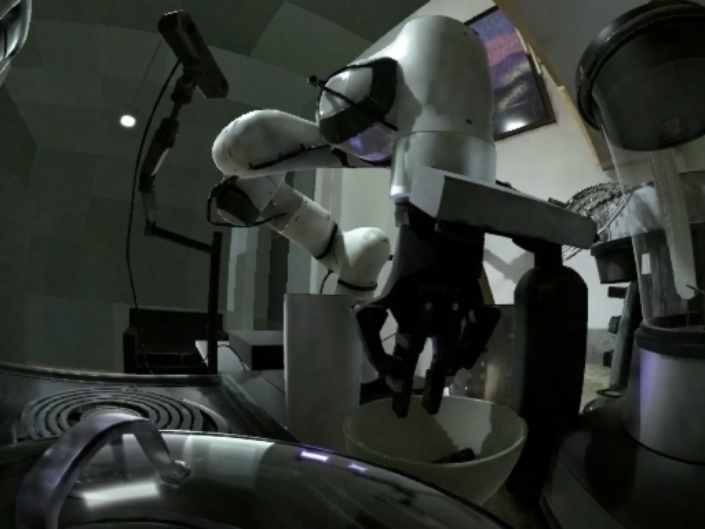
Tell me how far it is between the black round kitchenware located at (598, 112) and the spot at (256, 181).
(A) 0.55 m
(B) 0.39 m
A
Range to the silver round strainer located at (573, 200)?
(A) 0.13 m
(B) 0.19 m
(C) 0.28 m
C
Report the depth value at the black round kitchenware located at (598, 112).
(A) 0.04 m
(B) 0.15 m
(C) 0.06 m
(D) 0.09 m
B
